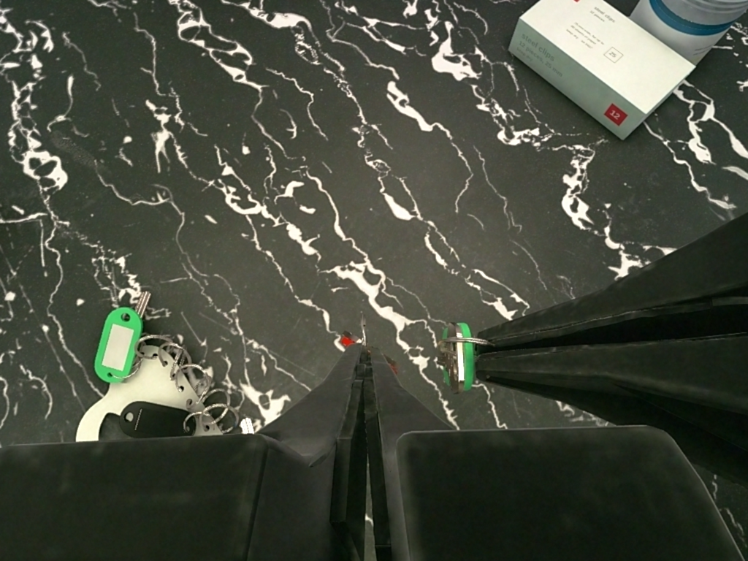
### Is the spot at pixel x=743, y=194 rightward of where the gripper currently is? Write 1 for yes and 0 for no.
1

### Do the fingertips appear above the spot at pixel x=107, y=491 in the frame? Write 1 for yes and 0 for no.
1

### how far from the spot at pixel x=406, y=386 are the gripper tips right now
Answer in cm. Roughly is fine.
roughly 16 centimeters

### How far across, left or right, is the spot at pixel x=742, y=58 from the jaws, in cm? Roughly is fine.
30 centimeters to the right

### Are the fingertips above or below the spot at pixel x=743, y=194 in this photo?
below

